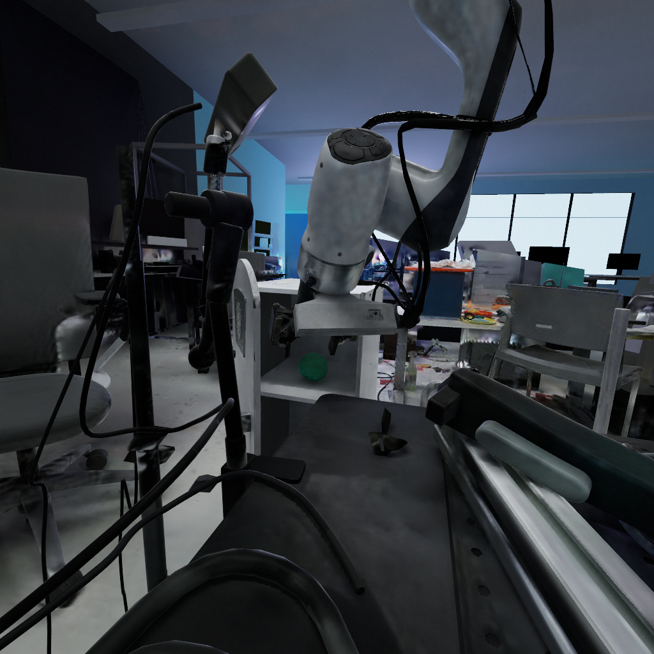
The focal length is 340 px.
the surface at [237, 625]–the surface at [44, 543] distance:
37 centimeters.
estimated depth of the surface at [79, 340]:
122 centimeters.
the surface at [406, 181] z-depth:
38 centimeters.
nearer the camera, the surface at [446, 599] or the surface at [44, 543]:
The surface at [446, 599].
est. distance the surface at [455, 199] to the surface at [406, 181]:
6 centimeters.
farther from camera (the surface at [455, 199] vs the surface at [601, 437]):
The surface at [455, 199].
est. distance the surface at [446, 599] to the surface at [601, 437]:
13 centimeters.
